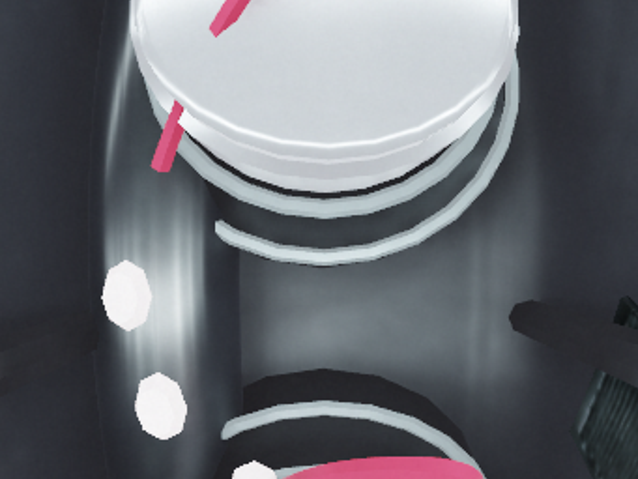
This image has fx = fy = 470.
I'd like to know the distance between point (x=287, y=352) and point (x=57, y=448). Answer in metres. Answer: 0.042m
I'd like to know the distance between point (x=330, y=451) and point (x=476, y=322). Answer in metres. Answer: 0.035m
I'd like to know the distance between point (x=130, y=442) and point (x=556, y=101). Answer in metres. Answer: 0.086m
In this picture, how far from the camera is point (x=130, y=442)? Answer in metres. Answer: 0.061m
